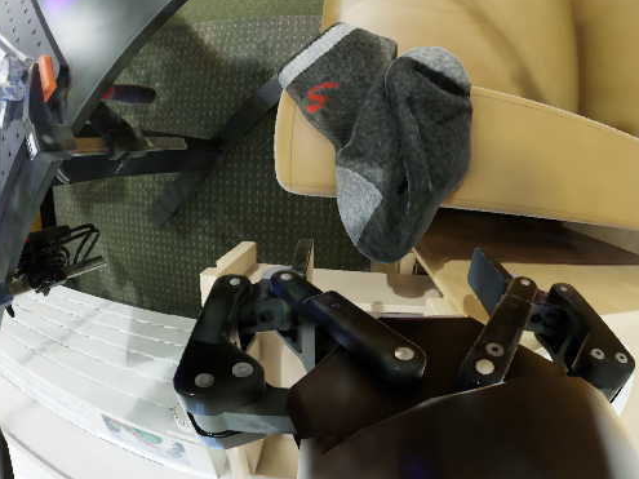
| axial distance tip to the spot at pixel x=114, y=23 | 6.4 cm |
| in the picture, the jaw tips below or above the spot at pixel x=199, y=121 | Below |
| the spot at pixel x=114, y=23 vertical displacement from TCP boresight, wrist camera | 16.9 cm up |
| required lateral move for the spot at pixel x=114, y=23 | Left |
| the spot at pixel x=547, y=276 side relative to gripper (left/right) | Right |
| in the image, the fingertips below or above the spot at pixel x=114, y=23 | Below |
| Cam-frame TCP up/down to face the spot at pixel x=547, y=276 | Down |
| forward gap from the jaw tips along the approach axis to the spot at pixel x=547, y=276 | 12.5 cm |
